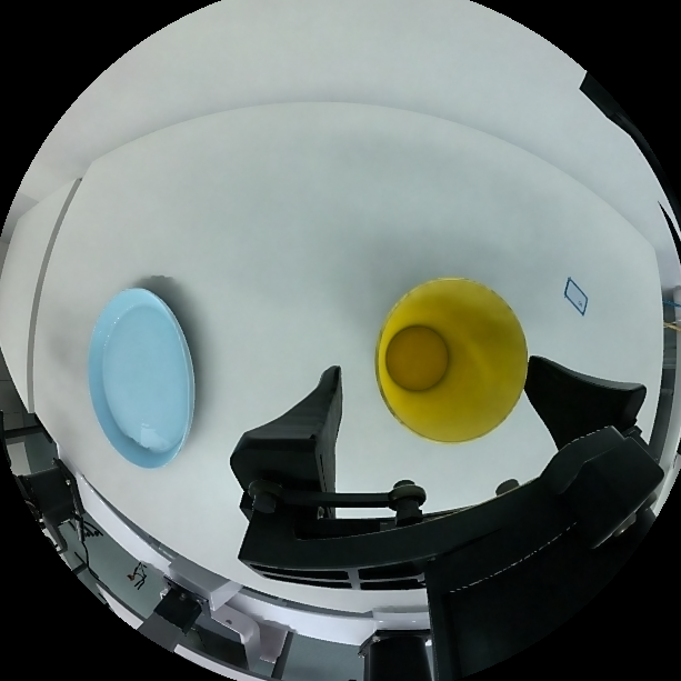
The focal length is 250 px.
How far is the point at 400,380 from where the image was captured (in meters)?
0.179

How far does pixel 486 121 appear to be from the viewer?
0.170m

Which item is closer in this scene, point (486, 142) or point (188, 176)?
point (486, 142)

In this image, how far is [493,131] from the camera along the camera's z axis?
179 millimetres

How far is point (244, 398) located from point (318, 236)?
14.7cm

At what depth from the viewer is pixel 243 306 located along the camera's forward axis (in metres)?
0.194

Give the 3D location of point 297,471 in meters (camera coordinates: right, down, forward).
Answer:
(-0.010, 0.030, 0.051)

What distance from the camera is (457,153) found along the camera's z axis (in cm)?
18.8

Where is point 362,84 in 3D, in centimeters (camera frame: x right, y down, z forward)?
(2.3, -28.5, 17.0)

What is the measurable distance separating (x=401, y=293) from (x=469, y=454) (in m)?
0.146

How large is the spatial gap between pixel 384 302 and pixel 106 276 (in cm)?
34.9

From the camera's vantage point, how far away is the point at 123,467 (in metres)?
0.199

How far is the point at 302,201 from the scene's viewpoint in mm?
196

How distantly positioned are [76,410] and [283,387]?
368 mm

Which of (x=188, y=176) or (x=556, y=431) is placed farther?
(x=188, y=176)

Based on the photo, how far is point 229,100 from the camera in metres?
0.197

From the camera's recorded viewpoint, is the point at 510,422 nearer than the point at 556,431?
No
